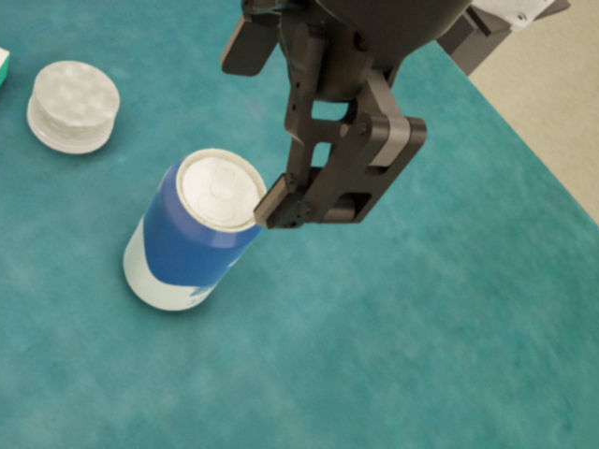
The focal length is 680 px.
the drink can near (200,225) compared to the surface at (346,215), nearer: The surface at (346,215).
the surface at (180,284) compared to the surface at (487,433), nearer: The surface at (180,284).
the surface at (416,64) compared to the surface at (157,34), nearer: The surface at (157,34).
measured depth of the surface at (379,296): 547 mm.
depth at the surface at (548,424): 561 mm.
